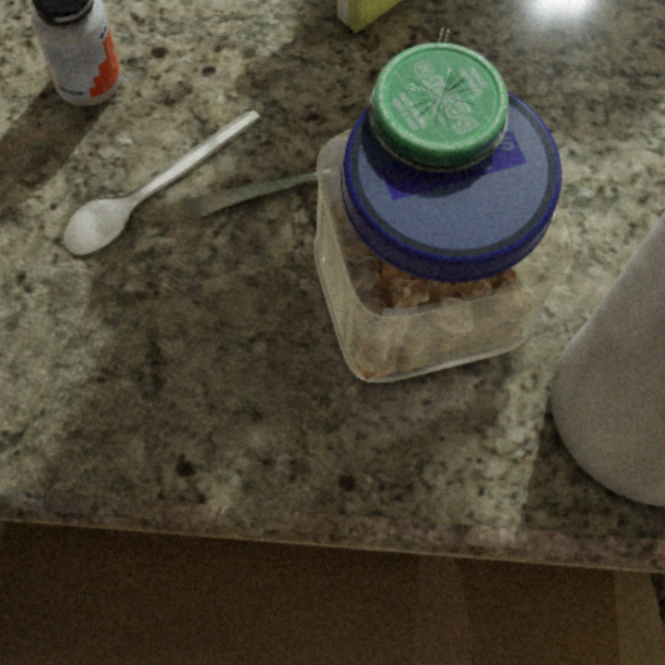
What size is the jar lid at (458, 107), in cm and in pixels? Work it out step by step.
Physical size ≈ 7.2 cm
Endpoints: (369, 107), (508, 107)
Size in pixels = 508 − 369 = 139 px
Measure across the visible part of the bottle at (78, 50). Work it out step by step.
Physical size ≈ 4.9 cm
Endpoints: (45, 60), (112, 42)
Size in pixels = √((112 − 45)² + (60 − 42)²) = 69 px
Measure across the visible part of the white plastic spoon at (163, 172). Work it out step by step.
Physical size ≈ 15.7 cm
Endpoints: (65, 246), (240, 116)
Size in pixels = √((240 − 65)² + (246 − 116)²) = 218 px
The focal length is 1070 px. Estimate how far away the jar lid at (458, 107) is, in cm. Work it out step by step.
Depth = focal length × physical size / size in pixels = 1070 × 7.2 / 139 = 55.4 cm
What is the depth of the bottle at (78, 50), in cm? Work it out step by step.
Depth = focal length × physical size / size in pixels = 1070 × 4.9 / 69 = 76.0 cm
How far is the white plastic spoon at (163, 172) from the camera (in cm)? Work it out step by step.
Depth = focal length × physical size / size in pixels = 1070 × 15.7 / 218 = 77.1 cm
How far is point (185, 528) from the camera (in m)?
0.666
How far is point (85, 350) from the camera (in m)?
0.709
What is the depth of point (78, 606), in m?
0.729
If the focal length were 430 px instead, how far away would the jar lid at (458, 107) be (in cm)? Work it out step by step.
Depth = focal length × physical size / size in pixels = 430 × 7.2 / 139 = 22.3 cm
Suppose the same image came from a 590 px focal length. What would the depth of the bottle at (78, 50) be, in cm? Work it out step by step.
Depth = focal length × physical size / size in pixels = 590 × 4.9 / 69 = 41.9 cm
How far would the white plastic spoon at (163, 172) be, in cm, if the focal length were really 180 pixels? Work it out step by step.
Depth = focal length × physical size / size in pixels = 180 × 15.7 / 218 = 13.0 cm
